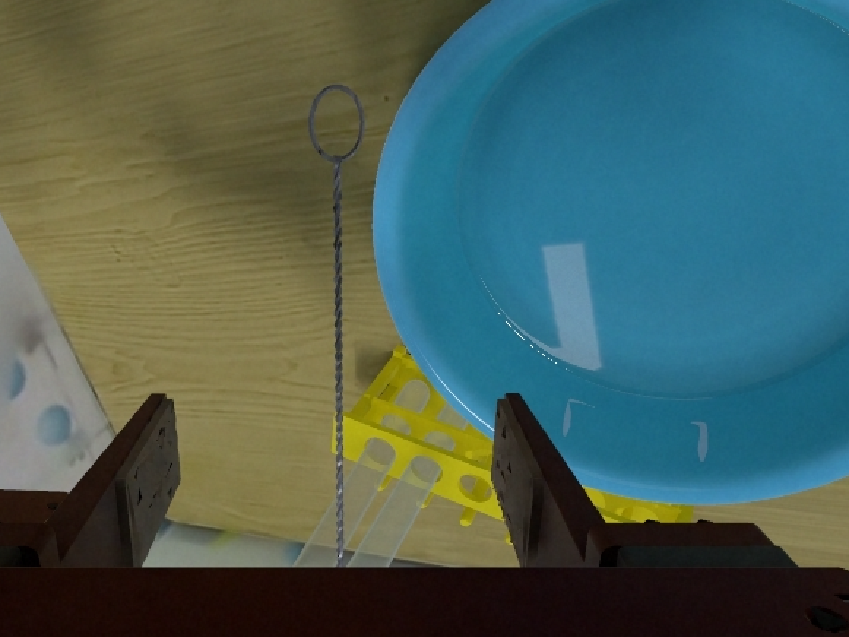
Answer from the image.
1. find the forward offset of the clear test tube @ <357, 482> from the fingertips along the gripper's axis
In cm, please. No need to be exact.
22 centimeters.
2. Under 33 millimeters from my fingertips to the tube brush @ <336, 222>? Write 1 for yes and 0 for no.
0
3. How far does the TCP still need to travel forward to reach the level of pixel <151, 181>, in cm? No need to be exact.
40 centimeters.
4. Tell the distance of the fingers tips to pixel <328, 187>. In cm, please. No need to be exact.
33 centimeters.
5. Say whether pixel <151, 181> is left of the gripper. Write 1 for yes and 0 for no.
1
